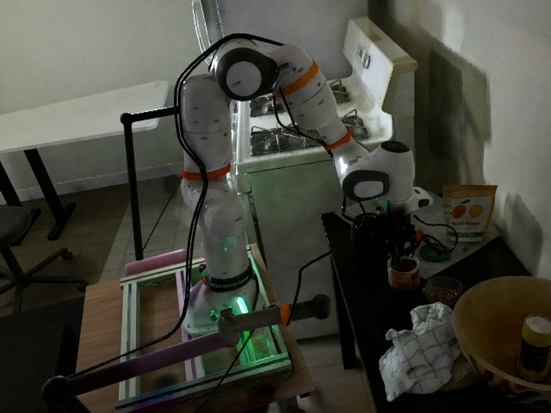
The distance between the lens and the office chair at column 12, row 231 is 8.2 ft.
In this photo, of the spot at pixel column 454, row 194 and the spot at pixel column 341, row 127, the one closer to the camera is the spot at pixel column 341, row 127.
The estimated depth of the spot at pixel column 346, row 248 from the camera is 5.1 ft.
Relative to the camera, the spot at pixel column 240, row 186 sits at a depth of 5.9 ft.
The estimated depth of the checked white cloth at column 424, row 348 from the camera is 3.5 ft.
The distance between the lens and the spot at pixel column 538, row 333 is 3.2 ft.
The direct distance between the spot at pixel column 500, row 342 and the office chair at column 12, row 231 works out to 7.5 ft.
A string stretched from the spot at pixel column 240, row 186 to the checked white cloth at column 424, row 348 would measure 3.1 ft.
